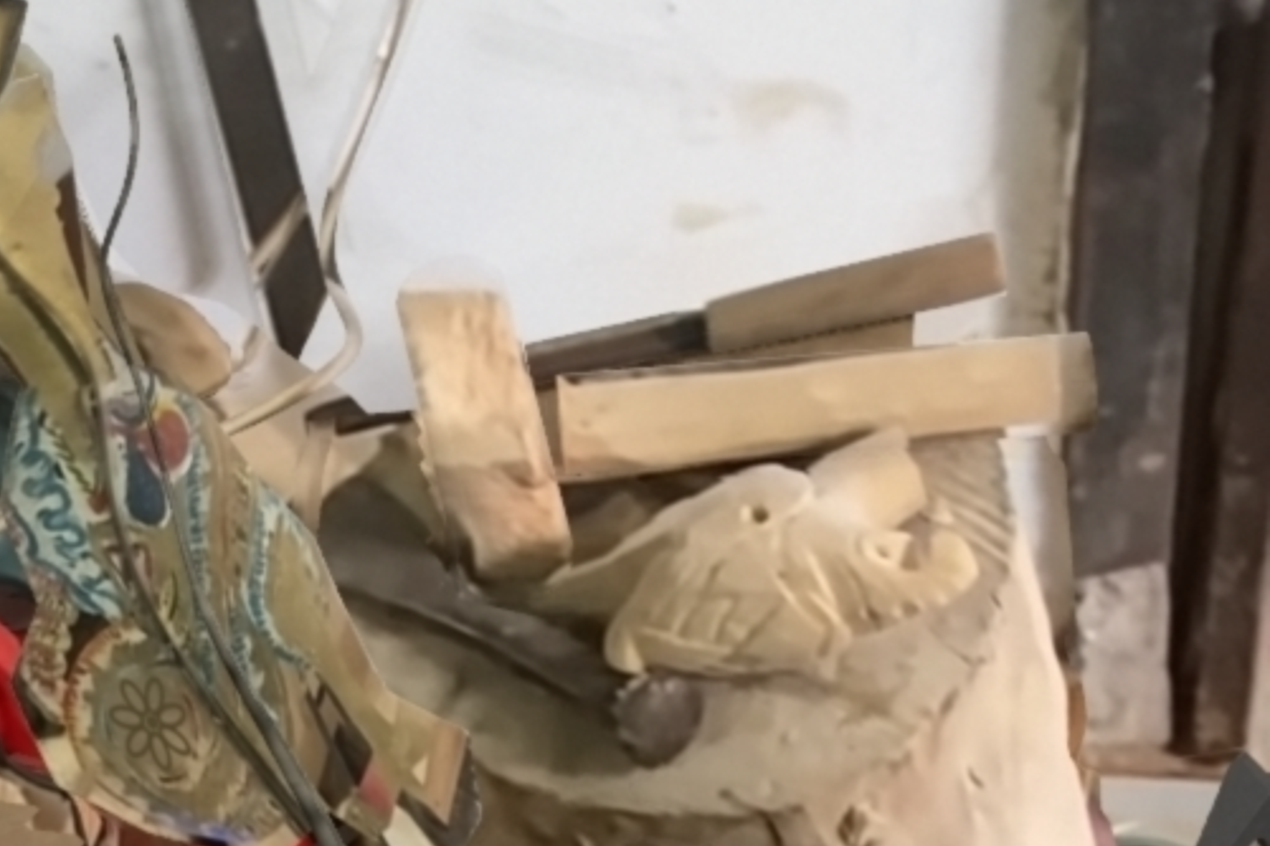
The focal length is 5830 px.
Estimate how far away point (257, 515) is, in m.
1.87
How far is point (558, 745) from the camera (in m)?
2.39
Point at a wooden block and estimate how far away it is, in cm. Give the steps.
Pixel: (1048, 388)
Endpoints: (560, 424), (1094, 381)
Span in the image = sqrt((1094 - 560)**2 + (424 - 381)**2) = 536 px
Physical span ~ 22.3 cm
Depth = focal length * physical span / span in the image = 5830 * 22.3 / 536 = 242.6 cm
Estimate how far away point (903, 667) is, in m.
2.40
